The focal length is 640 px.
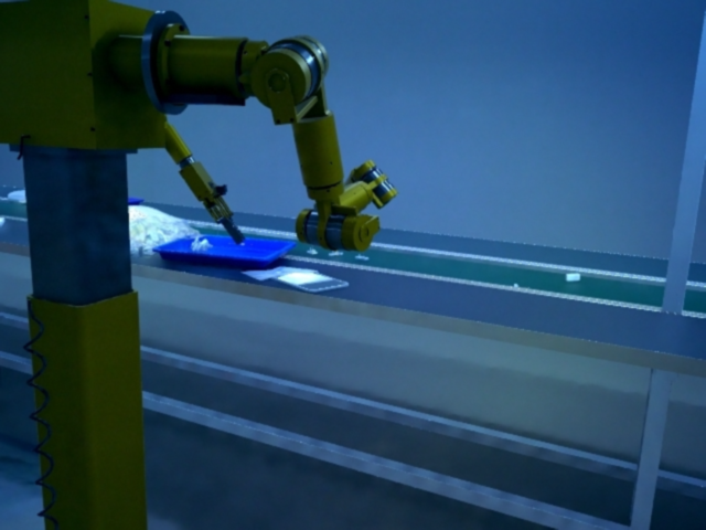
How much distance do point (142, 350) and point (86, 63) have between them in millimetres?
1752

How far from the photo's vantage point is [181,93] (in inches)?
43.74

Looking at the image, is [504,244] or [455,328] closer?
[455,328]

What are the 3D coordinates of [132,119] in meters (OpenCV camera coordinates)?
(-0.403, -0.266, 1.165)

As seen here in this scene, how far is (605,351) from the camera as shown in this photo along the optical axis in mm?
1184

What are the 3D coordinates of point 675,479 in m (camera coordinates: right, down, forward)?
(0.905, 0.602, 1.783)

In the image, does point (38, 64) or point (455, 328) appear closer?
point (38, 64)

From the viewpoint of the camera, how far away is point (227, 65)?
1.053 metres

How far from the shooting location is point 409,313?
1.349 meters

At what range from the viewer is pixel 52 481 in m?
1.333

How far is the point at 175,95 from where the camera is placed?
1.085 meters

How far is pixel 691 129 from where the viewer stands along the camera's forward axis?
4.330 ft

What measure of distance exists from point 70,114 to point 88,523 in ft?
2.686

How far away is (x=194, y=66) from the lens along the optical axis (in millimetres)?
1064

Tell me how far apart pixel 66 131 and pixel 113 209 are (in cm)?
18.4

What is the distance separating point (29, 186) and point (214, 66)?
456 mm

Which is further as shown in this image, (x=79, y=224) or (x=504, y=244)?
(x=504, y=244)

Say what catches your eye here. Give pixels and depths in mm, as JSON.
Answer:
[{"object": "clear plastic tray", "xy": [325, 286], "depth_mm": 1514}, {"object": "blue tray", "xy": [255, 253], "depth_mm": 1852}]
